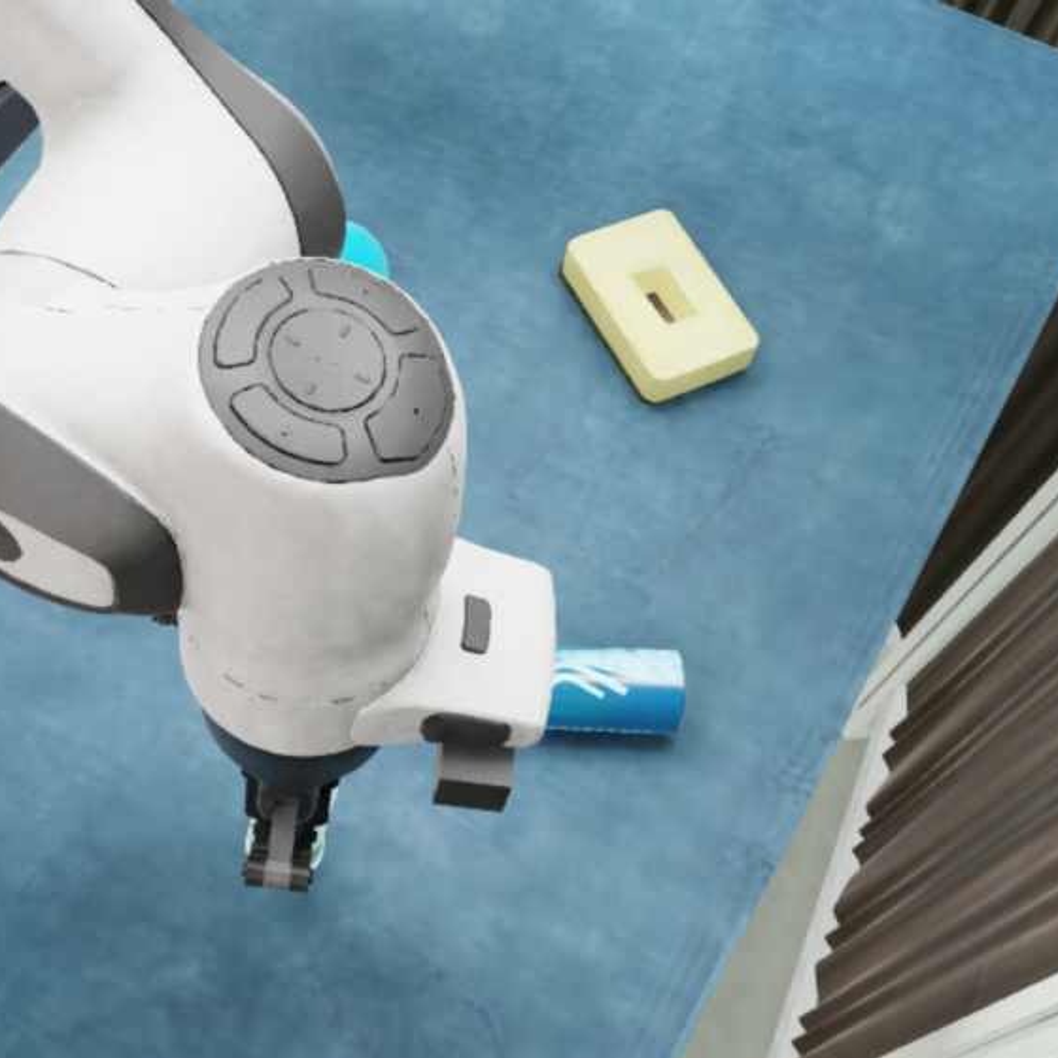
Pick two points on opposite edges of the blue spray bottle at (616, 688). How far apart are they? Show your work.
Physical size ≈ 4.1 cm
Endpoints: (614, 730), (618, 648)
Size in the image = √((618 - 614)² + (730 - 648)²) = 82 px
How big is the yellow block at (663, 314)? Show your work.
Physical size ≈ 11.2 cm
Endpoints: (606, 227), (708, 383)
Size in the image = √((708 - 606)² + (383 - 227)²) = 186 px
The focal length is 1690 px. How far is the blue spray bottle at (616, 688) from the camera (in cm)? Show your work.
Distance from the camera = focal length · physical size / size in the image = 1690 · 4.1 / 82 = 84.5 cm
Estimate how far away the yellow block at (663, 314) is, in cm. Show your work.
Distance from the camera = focal length · physical size / size in the image = 1690 · 11.2 / 186 = 101.8 cm
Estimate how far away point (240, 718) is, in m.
0.567
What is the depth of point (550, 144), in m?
1.055
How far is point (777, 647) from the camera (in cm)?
88.5
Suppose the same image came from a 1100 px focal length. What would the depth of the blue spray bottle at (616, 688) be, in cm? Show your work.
Distance from the camera = focal length · physical size / size in the image = 1100 · 4.1 / 82 = 55.0 cm
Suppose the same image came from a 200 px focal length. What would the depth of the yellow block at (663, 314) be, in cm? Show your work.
Distance from the camera = focal length · physical size / size in the image = 200 · 11.2 / 186 = 12.0 cm
